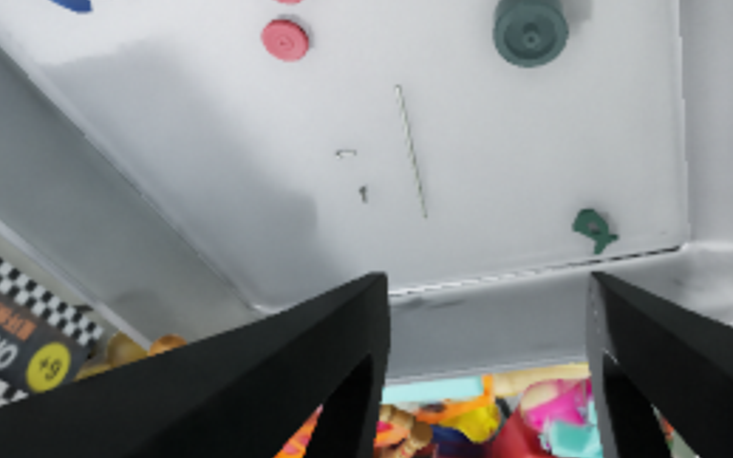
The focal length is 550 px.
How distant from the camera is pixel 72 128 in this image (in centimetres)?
21.4

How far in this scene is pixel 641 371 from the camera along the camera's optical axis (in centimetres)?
6.3

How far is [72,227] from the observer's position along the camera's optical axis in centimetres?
22.2

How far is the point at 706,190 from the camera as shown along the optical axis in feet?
0.564

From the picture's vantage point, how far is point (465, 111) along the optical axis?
17.9 centimetres

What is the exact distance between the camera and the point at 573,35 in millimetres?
149

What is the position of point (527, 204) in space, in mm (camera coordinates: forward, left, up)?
(206, -66, 11)

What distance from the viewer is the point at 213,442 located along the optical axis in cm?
4.6

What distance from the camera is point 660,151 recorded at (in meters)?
0.175

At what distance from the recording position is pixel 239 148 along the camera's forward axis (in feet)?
0.691

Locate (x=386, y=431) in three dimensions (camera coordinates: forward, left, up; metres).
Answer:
(0.311, -0.019, -0.101)
